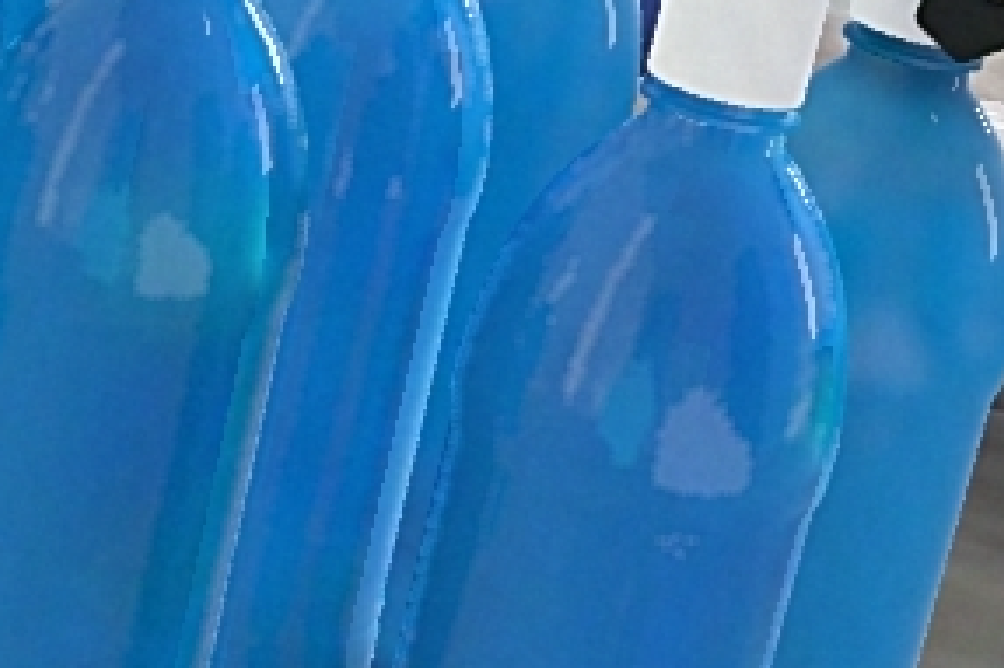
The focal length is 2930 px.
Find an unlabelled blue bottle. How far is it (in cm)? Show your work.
Location: (659, 407)
Edge pixels: (438, 466), (801, 546)
Apparent span = √((801 - 438)² + (546 - 466)²) = 372 px
True span ≈ 7.2 cm
Distance = focal length × true span / apparent span = 2930 × 7.2 / 372 = 56.7 cm
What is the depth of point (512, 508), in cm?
56.4
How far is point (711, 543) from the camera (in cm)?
55.6
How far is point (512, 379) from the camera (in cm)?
56.2
